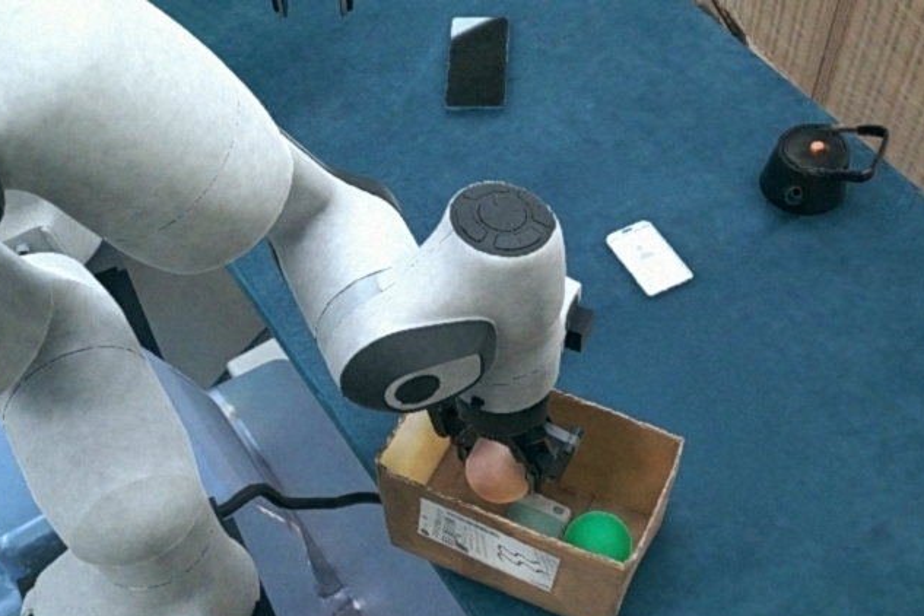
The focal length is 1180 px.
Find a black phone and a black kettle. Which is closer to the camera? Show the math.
Black phone: pixel (480, 69), depth ≈ 147.1 cm
Black kettle: pixel (796, 190), depth ≈ 128.6 cm
Compare the depths: 128.6 < 147.1
Closer to the camera: black kettle
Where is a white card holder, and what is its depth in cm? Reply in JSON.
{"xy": [654, 275], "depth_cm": 128.5}
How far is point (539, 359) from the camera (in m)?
0.85
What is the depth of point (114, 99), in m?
0.52
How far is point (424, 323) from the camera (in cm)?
76.9
